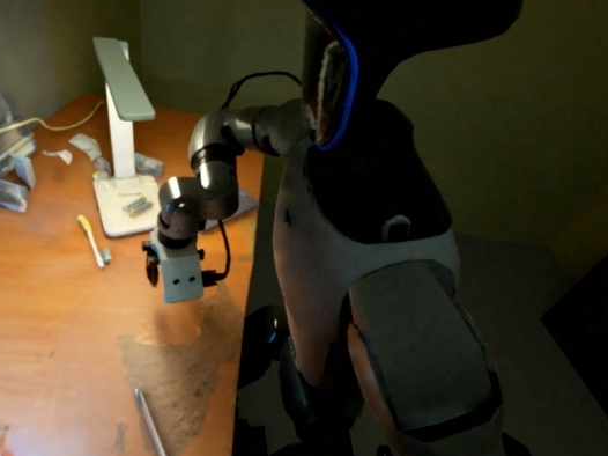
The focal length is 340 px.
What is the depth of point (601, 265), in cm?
147.0
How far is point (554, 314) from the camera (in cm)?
164.5
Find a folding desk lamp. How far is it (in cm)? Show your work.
Position in the image: (118, 221)
Opposite edges: (117, 39), (129, 233)
Size in pixels = √((129 - 117)² + (233 - 39)²) = 194 px
Actual size ≈ 34.4 cm
Depth = focal length · actual size / size in pixels = 340 · 34.4 / 194 = 60.3 cm
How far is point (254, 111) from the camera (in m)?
0.471
